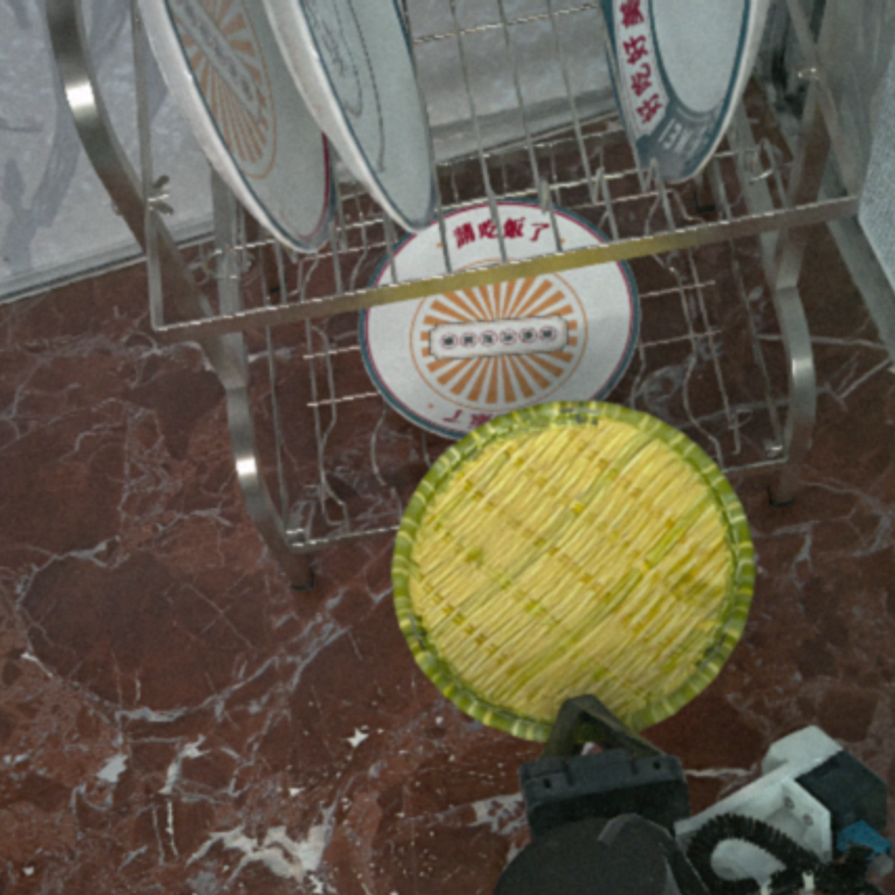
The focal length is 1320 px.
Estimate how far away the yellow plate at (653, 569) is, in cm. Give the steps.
Actual size ≈ 18.0 cm
Opposite edges: (393, 588), (754, 548)
Apparent size = √((754 - 393)² + (588 - 548)²) = 363 px
Distance from the camera = focal length × actual size / apparent size = 1320 × 18.0 / 363 = 65.5 cm
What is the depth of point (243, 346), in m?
0.76
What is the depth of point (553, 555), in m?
0.68
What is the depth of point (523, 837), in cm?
77.9
